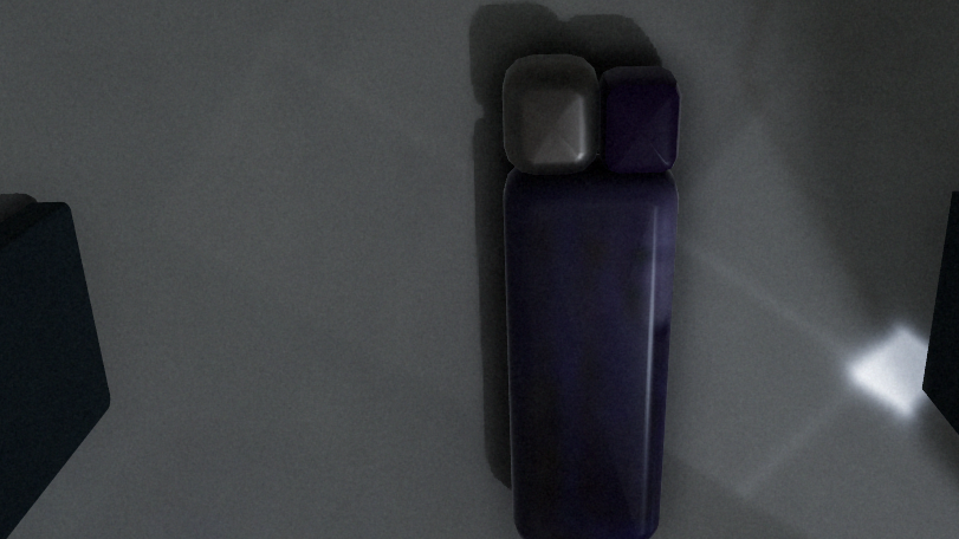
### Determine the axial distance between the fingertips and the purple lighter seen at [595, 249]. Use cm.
Approx. 3.3 centimetres.

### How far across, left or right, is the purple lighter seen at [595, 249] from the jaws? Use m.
Right: 0.011 metres.

